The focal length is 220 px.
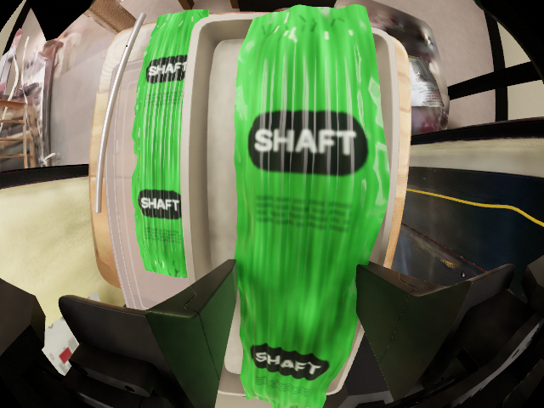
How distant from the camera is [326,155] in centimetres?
7.8

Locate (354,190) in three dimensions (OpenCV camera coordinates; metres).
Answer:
(0.030, -0.005, 0.077)

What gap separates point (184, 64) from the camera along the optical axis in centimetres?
14.6

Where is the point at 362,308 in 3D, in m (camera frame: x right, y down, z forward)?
(0.039, 0.044, 0.082)

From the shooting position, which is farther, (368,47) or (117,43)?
(117,43)

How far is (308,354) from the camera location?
9.7cm

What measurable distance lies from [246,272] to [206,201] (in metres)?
0.053

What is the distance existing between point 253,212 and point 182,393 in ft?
0.235

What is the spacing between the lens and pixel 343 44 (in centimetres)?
6.7

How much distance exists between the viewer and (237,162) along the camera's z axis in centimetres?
9.6

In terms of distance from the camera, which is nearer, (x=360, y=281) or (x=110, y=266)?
(x=360, y=281)

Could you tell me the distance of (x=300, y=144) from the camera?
8.0 centimetres

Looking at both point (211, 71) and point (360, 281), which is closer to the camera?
point (360, 281)

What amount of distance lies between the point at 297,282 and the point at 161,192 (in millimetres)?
135

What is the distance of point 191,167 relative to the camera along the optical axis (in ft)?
0.349

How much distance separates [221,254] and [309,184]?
7.8cm

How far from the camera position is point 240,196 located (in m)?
0.100
